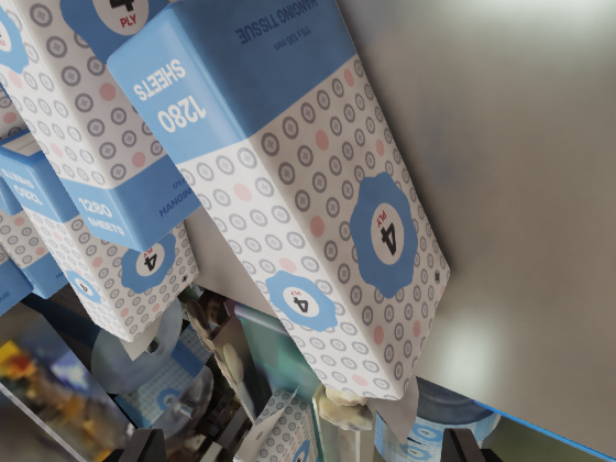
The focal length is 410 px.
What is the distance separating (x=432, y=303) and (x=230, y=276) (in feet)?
1.234

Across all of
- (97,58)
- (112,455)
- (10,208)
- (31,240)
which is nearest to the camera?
(112,455)

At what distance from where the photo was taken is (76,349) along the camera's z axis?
1594 mm

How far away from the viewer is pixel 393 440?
1.506 metres

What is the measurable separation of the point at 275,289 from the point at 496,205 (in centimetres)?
20.5

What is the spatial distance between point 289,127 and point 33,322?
132.3cm

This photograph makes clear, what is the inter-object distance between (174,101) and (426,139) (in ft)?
0.690

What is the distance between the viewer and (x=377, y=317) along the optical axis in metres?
0.308

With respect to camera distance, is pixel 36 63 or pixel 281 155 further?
pixel 36 63

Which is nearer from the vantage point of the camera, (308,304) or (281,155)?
(281,155)

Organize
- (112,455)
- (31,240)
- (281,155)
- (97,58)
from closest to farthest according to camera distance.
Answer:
1. (112,455)
2. (281,155)
3. (97,58)
4. (31,240)

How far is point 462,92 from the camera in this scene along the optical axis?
1.011 ft

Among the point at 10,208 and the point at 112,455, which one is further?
the point at 10,208

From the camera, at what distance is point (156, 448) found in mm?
122

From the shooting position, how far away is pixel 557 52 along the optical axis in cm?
26.2

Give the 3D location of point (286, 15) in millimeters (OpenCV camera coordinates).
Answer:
(-13, -139, 260)

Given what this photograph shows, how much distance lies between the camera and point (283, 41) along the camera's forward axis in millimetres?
255

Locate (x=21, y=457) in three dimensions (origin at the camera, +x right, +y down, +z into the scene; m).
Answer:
(-1.026, 0.809, 1.513)

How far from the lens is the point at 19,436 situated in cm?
148.5

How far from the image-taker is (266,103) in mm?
240

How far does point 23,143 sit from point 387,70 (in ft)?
1.246

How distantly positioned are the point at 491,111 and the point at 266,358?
63.2cm

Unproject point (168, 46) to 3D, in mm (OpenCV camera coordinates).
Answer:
(-73, -98, 214)
